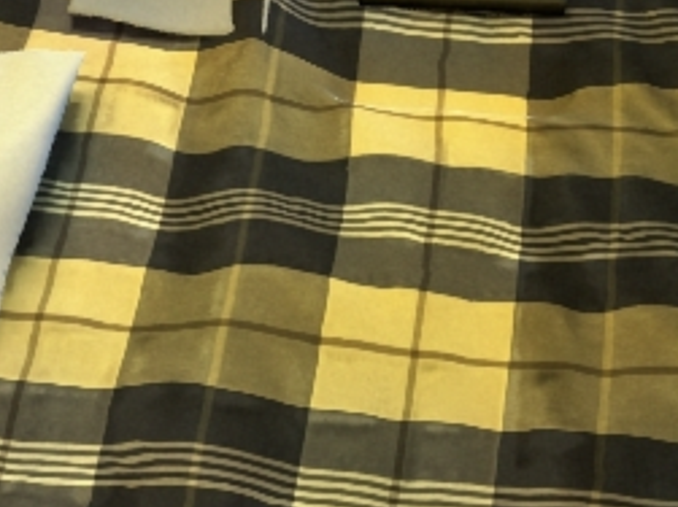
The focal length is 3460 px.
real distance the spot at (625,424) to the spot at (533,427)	0.07 m
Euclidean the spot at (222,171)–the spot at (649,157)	0.36 m
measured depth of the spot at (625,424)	2.69 m
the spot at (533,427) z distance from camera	2.69 m
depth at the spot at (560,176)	2.91 m
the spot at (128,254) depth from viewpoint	2.83 m
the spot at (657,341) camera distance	2.75 m
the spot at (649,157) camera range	2.93 m
